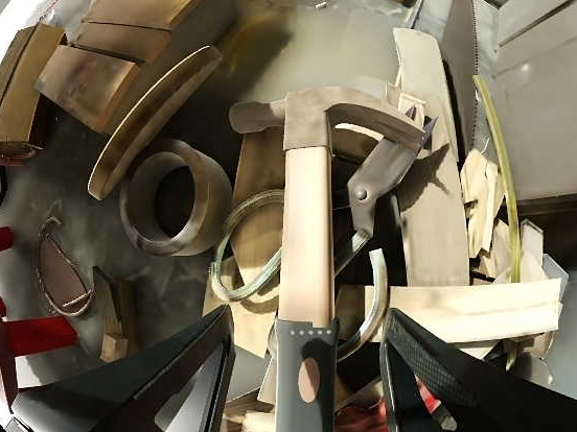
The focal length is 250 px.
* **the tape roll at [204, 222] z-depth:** 18.8 centimeters
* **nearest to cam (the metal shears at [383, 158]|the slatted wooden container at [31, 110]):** the metal shears
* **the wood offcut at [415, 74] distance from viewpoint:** 19.8 centimeters
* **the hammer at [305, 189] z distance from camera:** 15.2 centimeters
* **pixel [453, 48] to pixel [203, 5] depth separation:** 2.9 centimeters
